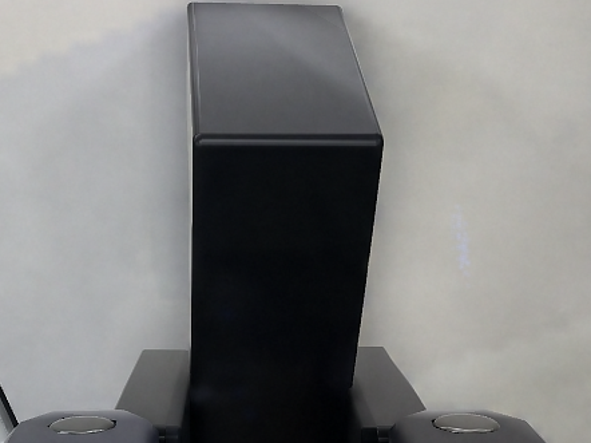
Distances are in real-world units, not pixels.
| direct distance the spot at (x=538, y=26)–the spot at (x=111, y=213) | 5.4 centimeters |
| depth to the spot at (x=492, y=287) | 13.3 centimeters |
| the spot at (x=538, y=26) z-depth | 11.0 centimeters |
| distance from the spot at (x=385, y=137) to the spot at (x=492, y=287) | 2.8 centimeters |
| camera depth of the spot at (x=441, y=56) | 11.2 centimeters |
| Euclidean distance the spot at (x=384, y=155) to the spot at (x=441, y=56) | 1.4 centimeters |
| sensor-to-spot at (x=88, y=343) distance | 13.5 centimeters |
